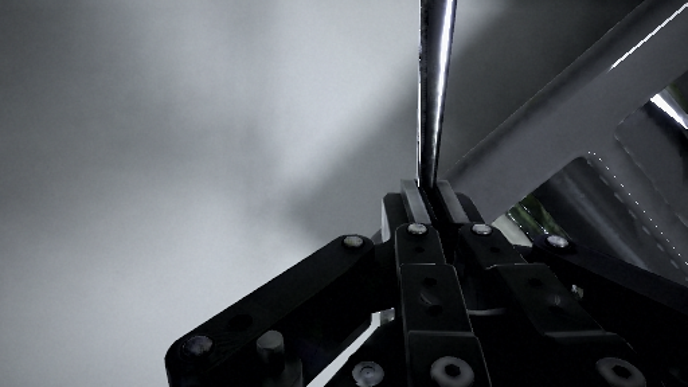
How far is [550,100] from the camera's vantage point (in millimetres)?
203

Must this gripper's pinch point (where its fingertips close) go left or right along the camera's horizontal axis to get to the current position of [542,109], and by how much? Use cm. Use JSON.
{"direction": "right", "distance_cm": 6.3}

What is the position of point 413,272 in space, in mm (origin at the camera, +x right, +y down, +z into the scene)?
(15, 17, 95)

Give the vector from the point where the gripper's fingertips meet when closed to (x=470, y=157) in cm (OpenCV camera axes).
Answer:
(3.4, -2.2, 5.1)

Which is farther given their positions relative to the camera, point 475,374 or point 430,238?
point 430,238

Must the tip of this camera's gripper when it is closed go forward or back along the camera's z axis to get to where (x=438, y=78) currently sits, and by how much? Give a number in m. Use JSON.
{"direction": "back", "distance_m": 0.026}

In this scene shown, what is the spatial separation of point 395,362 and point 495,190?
0.156m

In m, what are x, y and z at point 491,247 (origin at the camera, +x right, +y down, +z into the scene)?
(0.038, 0.014, 0.113)

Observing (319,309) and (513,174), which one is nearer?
(319,309)

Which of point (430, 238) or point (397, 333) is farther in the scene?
point (430, 238)

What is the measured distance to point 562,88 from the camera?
20.1cm

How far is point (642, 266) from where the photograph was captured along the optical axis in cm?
32.3

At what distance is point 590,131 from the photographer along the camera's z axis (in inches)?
8.10

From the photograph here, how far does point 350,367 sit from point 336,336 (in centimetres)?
3.0

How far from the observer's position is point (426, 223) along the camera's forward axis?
13.0 centimetres

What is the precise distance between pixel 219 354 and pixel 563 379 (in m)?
0.059

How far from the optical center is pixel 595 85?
0.197 metres

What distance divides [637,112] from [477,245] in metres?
0.255

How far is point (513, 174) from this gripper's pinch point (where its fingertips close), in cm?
7.4

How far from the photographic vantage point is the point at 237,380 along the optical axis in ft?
0.272

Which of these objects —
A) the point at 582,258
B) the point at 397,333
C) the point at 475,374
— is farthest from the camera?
the point at 582,258

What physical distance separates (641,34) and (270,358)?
20.2 cm

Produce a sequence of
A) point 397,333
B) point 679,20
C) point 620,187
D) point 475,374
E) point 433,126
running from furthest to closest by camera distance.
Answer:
point 620,187
point 679,20
point 433,126
point 397,333
point 475,374

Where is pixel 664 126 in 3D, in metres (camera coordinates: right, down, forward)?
(0.221, -0.046, 0.304)

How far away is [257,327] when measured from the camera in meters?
0.086

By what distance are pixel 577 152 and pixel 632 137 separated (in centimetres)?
12.4

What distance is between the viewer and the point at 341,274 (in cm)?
10.4
